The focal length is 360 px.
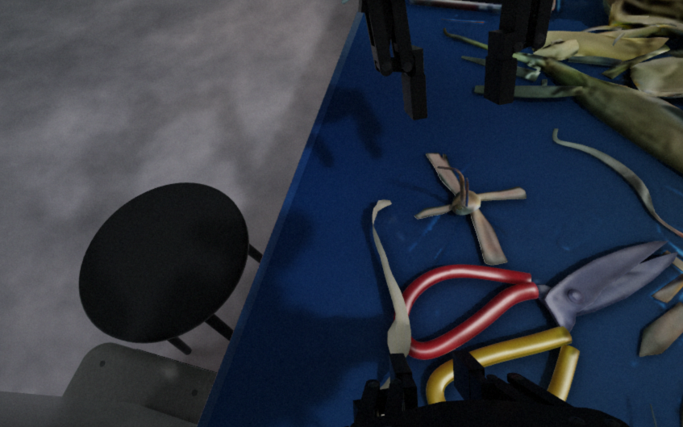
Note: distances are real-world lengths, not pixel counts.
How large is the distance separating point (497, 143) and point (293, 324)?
24.6 centimetres

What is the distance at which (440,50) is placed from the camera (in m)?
0.42

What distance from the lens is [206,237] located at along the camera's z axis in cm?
67.8

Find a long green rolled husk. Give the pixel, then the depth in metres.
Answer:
(622, 110), 0.331 metres

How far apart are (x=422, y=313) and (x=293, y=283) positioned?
0.10 metres

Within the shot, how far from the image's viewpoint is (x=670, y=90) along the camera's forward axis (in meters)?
0.34

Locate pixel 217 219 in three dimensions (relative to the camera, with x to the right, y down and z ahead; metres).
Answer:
(-0.240, 0.010, 0.696)

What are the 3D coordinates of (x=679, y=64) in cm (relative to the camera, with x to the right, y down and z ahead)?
(32.6, -14.5, 35.8)

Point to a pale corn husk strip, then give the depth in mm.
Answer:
(401, 345), 246 mm

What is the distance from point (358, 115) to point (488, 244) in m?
0.18

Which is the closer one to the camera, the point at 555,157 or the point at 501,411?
the point at 501,411

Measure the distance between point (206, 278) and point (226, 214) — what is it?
129 millimetres

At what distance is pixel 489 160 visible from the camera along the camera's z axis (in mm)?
337

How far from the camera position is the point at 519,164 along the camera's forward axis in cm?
33.2

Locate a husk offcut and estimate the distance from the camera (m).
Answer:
(656, 331), 0.253 m

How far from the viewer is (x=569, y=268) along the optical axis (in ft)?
0.92

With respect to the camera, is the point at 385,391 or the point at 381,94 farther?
the point at 381,94

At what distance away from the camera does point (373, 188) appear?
332 millimetres

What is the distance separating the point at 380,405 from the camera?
0.506ft

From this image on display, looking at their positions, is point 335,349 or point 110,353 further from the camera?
point 110,353
